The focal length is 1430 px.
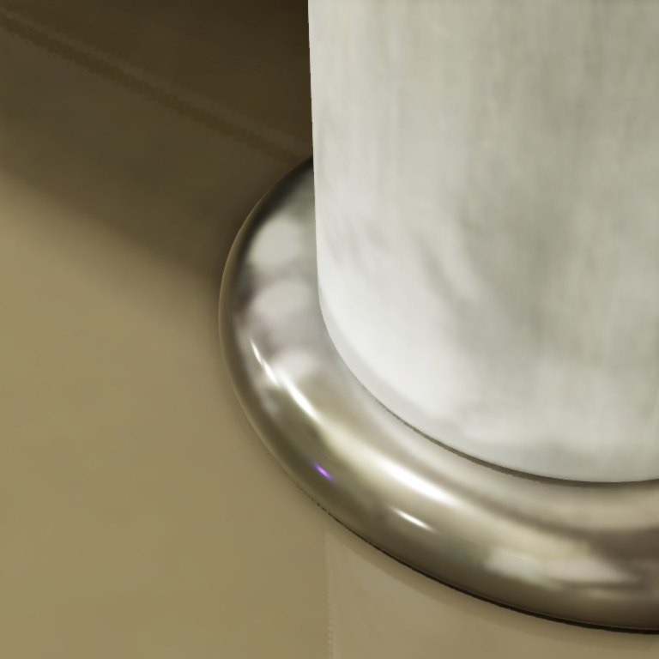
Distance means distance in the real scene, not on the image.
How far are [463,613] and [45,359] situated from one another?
130 millimetres

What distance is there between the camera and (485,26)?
0.24 m

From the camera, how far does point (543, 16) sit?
9.16 inches

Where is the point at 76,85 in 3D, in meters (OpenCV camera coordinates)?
(-0.081, -0.078, 0.459)

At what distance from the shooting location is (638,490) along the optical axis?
30.8cm

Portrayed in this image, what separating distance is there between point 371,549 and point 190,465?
0.05m

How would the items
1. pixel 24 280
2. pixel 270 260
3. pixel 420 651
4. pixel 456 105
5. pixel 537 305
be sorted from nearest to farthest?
pixel 456 105
pixel 537 305
pixel 420 651
pixel 270 260
pixel 24 280

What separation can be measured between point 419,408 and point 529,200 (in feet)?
0.23

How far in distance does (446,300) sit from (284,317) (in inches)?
2.90

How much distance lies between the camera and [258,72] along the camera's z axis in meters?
0.46

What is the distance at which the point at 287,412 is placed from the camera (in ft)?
1.10

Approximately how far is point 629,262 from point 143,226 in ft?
0.59

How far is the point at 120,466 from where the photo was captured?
342mm

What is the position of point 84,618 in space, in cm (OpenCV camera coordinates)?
(-5.3, 6.3, 31.1)

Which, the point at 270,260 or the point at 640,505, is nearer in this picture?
the point at 640,505

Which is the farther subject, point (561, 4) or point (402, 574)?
point (402, 574)

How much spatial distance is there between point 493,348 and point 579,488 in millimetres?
43

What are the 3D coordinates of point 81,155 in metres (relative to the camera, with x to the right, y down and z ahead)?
(-0.075, -0.053, 0.432)

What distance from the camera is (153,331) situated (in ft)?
1.23

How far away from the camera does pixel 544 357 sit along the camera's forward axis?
284mm

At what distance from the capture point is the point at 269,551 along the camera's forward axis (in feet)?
1.06

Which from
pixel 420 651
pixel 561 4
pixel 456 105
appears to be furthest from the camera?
pixel 420 651

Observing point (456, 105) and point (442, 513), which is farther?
point (442, 513)
